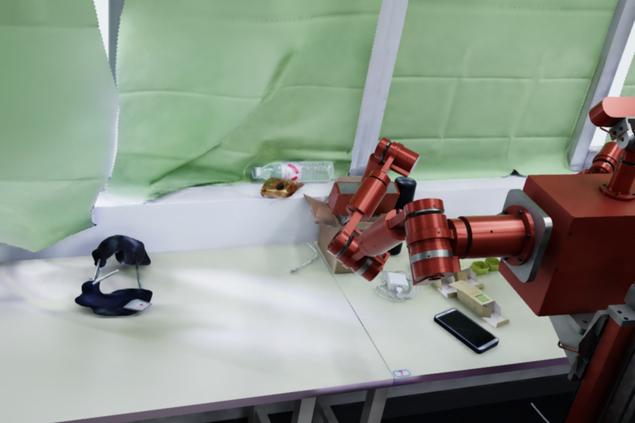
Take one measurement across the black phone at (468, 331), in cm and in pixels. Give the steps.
Physical size ≈ 15.8 cm
Edge pixels: (441, 312), (491, 348)
Size in the image = √((491 − 441)² + (348 − 312)²) = 62 px
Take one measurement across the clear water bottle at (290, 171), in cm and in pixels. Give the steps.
Physical size ≈ 20.9 cm
Edge pixels: (260, 171), (334, 171)
Size in the image = 334 − 260 = 74 px
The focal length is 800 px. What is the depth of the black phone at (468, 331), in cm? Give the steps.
Depth = focal length × physical size ÷ size in the image = 800 × 15.8 ÷ 62 = 203.9 cm
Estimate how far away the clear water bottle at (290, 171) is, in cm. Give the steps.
Depth = focal length × physical size ÷ size in the image = 800 × 20.9 ÷ 74 = 225.9 cm
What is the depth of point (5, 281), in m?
1.95
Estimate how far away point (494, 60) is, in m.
2.26
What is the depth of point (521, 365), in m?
1.91
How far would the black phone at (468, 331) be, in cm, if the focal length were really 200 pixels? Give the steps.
Depth = focal length × physical size ÷ size in the image = 200 × 15.8 ÷ 62 = 51.0 cm
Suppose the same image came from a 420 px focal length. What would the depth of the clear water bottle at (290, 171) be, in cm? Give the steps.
Depth = focal length × physical size ÷ size in the image = 420 × 20.9 ÷ 74 = 118.6 cm
